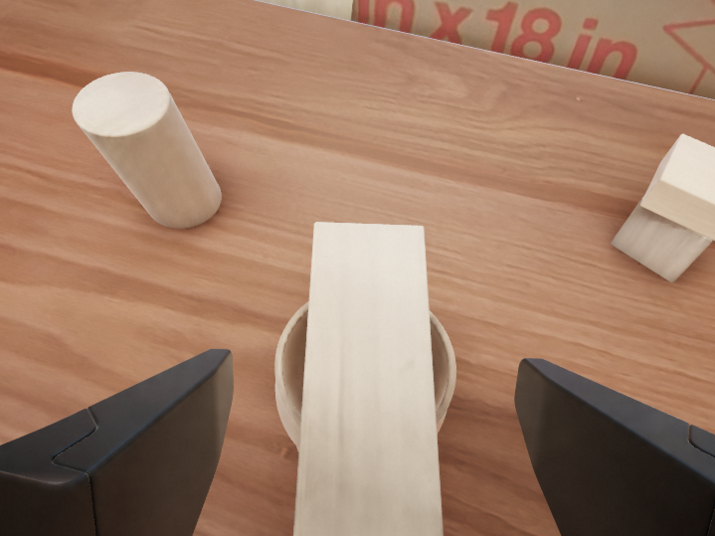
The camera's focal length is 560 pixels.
Looking through the camera, pixel (279, 173) is about 25 centimeters away.
Between the wooden cylinder near (176, 170) and the wooden rectangular block near (367, 376), the greater distance from the camera belongs to the wooden cylinder.
Looking at pixel (448, 255) and pixel (338, 276), the one further back is pixel (448, 255).
